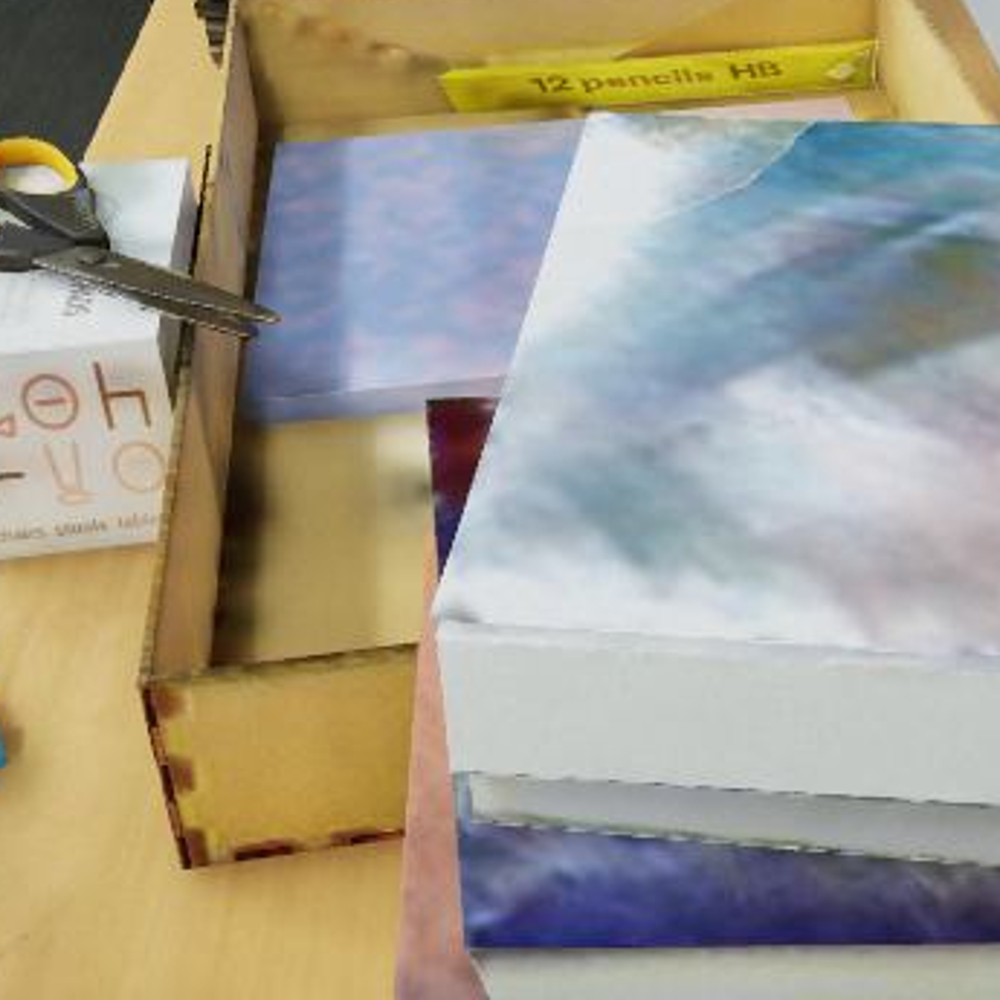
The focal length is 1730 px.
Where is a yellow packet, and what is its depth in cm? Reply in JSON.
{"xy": [830, 59], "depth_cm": 95.9}
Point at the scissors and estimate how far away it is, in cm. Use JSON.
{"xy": [143, 285], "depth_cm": 61.8}
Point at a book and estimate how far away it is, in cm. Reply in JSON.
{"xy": [850, 546], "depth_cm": 27.5}
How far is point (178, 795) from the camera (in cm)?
50.4
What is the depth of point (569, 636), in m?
0.261
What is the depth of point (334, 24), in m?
0.901
